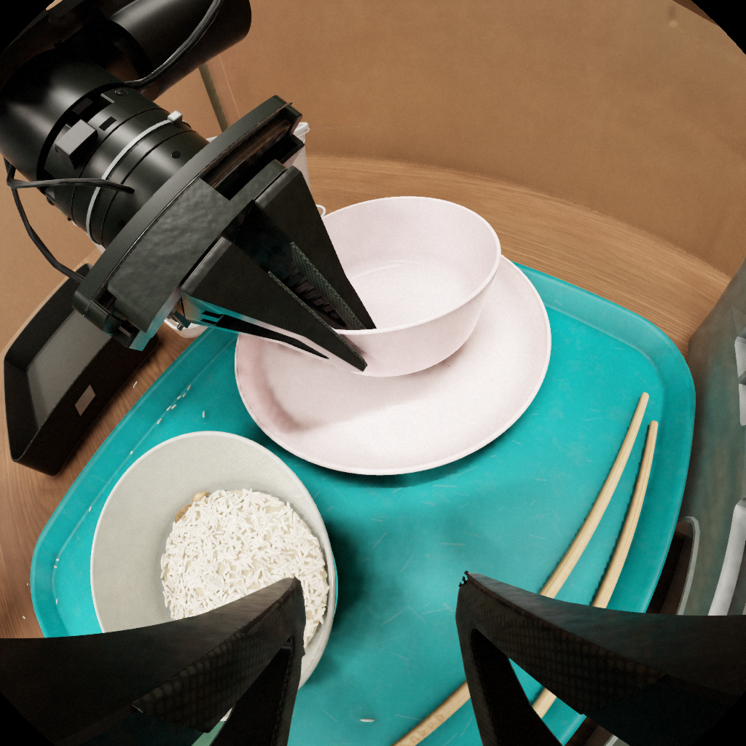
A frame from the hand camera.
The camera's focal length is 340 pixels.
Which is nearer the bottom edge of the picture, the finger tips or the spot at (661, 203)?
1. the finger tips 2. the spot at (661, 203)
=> 1
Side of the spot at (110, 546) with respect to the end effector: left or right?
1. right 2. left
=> 2
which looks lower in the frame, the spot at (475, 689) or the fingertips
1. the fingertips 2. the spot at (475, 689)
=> 2
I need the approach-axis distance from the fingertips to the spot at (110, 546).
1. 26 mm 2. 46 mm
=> 2
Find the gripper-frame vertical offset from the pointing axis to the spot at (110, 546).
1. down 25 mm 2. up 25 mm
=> 1
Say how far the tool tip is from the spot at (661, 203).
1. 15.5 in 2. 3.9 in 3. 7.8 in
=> 1
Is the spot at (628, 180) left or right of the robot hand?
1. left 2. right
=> 2
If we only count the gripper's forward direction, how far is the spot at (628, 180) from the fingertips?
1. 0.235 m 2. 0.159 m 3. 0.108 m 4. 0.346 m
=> 2
